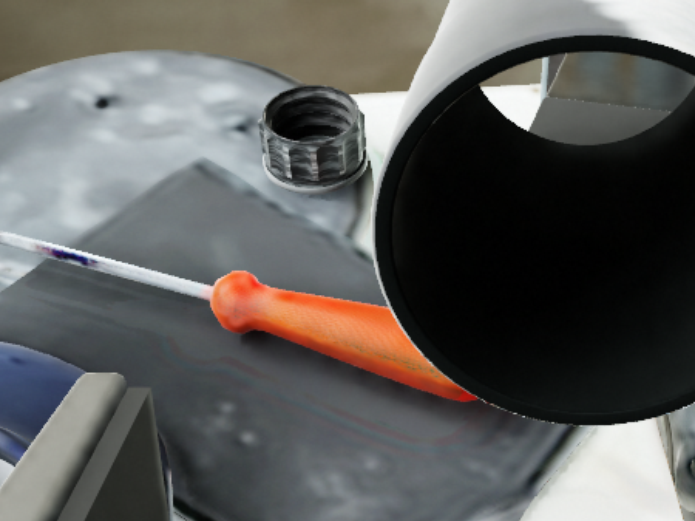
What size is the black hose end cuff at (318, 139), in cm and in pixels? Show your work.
True span ≈ 4.6 cm
Edges: (261, 145), (366, 134)
Span in pixels = √((366 − 261)² + (145 − 134)²) = 106 px
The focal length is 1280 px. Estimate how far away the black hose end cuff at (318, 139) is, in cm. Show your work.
Depth = focal length × true span ÷ span in pixels = 1280 × 4.6 ÷ 106 = 55.5 cm
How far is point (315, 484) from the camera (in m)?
0.449
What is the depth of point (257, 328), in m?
0.481
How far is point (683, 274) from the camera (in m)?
0.179
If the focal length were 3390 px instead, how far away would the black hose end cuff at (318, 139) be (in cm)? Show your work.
Depth = focal length × true span ÷ span in pixels = 3390 × 4.6 ÷ 106 = 147.1 cm
